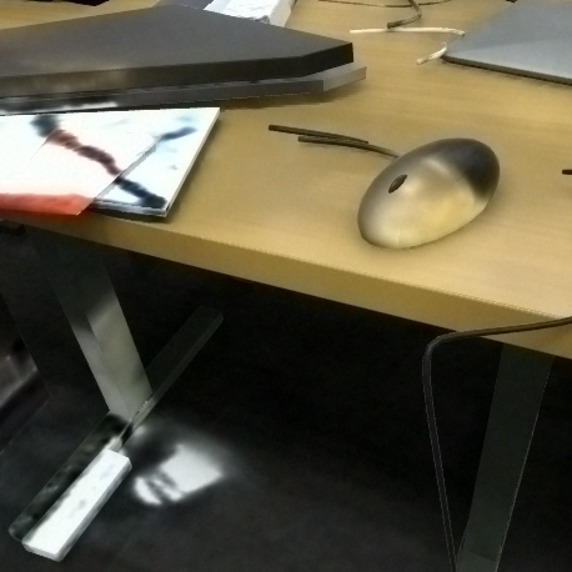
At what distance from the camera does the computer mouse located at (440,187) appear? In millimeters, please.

about 338 mm

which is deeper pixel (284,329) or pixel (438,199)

pixel (284,329)

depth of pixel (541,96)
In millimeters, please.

about 478 mm

